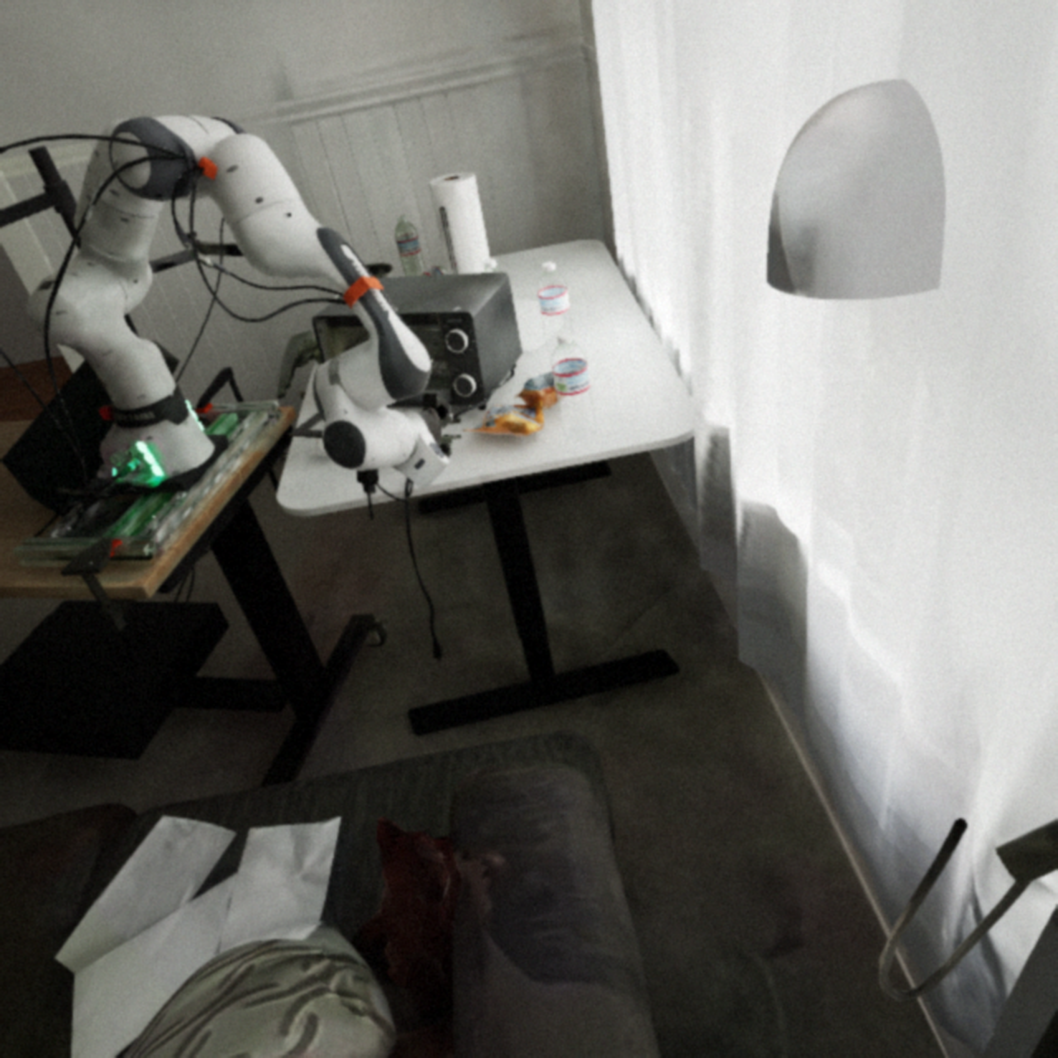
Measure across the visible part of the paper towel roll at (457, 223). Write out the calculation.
Physical size ≈ 11.5 cm
Opposite edges: (438, 228), (482, 219)
Size in the image = √((482 - 438)² + (228 - 219)²) = 45 px
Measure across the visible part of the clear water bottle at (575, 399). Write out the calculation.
Physical size ≈ 17.9 cm
Opposite edges: (566, 344), (582, 441)
Size in the image = √((582 - 566)² + (441 - 344)²) = 98 px
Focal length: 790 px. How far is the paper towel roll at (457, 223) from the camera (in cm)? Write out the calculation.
Depth = focal length · physical size / size in the image = 790 · 11.5 / 45 = 201.9 cm
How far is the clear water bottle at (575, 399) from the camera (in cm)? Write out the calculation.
Depth = focal length · physical size / size in the image = 790 · 17.9 / 98 = 144.3 cm
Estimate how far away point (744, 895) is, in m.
1.486
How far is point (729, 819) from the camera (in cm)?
161.3
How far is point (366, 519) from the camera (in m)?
2.709
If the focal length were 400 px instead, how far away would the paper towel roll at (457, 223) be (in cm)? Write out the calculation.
Depth = focal length · physical size / size in the image = 400 · 11.5 / 45 = 102.2 cm
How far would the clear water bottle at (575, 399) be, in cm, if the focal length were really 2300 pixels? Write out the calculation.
Depth = focal length · physical size / size in the image = 2300 · 17.9 / 98 = 420.1 cm
